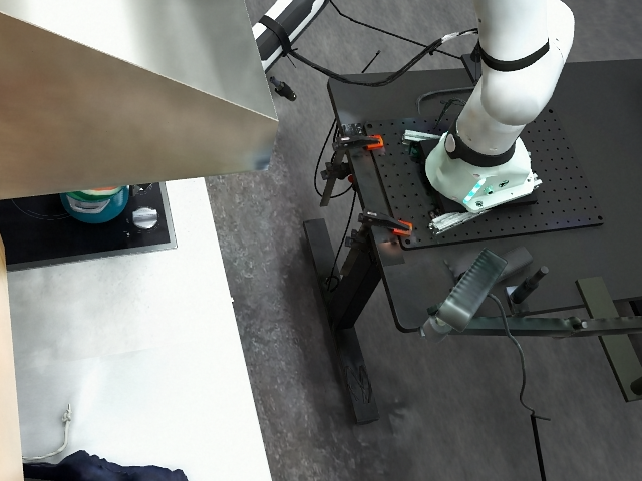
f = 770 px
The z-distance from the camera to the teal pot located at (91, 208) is 1.19 metres.
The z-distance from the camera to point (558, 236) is 1.59 metres.
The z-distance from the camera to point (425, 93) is 1.70 metres.
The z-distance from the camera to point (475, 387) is 2.21 metres.
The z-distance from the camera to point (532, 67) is 1.18 metres.
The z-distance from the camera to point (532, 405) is 2.22 metres.
